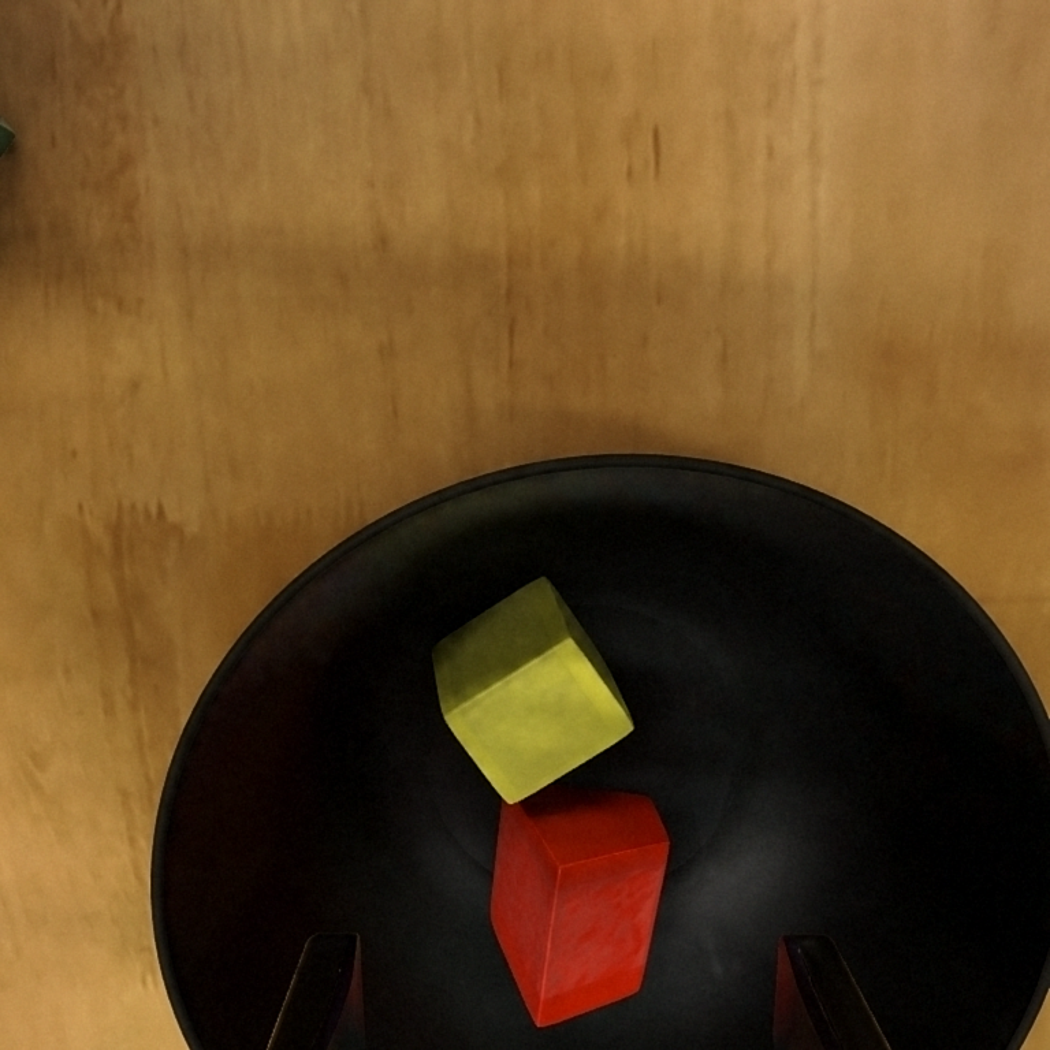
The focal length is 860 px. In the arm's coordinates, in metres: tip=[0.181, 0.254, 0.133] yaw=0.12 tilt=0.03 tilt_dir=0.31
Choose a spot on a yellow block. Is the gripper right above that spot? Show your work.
Yellow block: pixel (520, 669)
Going straight down, the gripper lands at: (547, 775)
Error right in the image ≈ -0.006 m
Error up in the image ≈ 0.026 m
Image right, in the arm's axes = (cos(yaw), sin(yaw)) = (cos(0.12), sin(0.12)) = (0.993, 0.120)
Image up, in the arm's axes = (-sin(yaw), cos(yaw)) = (-0.120, 0.993)
Move = error right × image right + error up × image up = -0.006 × (0.993, 0.120) + 0.026 × (-0.120, 0.993) = (-0.009, 0.025) m
Target = tip + move = (0.181, 0.254) + (-0.009, 0.025) = (0.172, 0.279) m
Distance to move = √((-0.009)² + 0.025²) = 0.027 m
Lined up (within 0.02 m)? 0.027 ≥ 0.02, so no
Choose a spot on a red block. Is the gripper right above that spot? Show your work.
Red block: pixel (566, 864)
Going straight down, the gripper lands at: (547, 775)
Error right in the image ≈ 0.004 m
Error up in the image ≈ -0.016 m
Image right, in the arm's axes = (cos(yaw), sin(yaw)) = (cos(0.12), sin(0.12)) = (0.993, 0.120)
Image up, in the arm's axes = (-sin(yaw), cos(yaw)) = (-0.120, 0.993)
Move = error right × image right + error up × image up = 0.004 × (0.993, 0.120) + (-0.016) × (-0.120, 0.993) = (0.006, -0.015) m
Target = tip + move = (0.181, 0.254) + (0.006, -0.015) = (0.187, 0.239) m
Distance to move = √(0.006² + (-0.015)²) = 0.016 m
Lined up (within 0.02 m)? 0.016 < 0.02, so yes
